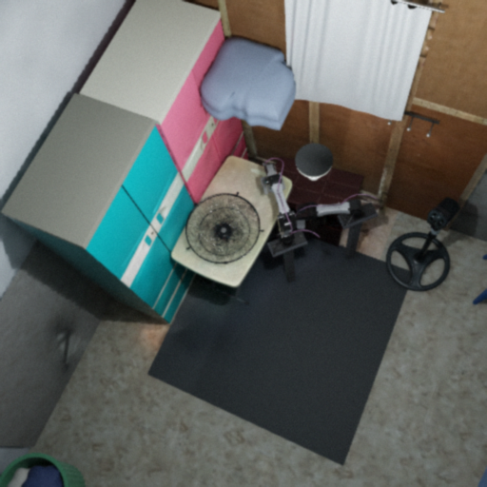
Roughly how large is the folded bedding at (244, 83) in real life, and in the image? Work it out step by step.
Physical size ≈ 47.2 cm
Edges: (208, 72), (294, 99)
Size in the image = sqrt((294 - 208)^2 + (99 - 72)^2) = 90 px
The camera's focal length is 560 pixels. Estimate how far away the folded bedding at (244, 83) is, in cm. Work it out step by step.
Depth = focal length * physical size / size in the image = 560 * 47.2 / 90 = 293.7 cm
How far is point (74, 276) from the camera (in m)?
3.493
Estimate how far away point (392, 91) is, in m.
2.806
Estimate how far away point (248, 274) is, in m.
4.072
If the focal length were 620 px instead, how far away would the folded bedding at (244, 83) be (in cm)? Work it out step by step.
Depth = focal length * physical size / size in the image = 620 * 47.2 / 90 = 325.2 cm
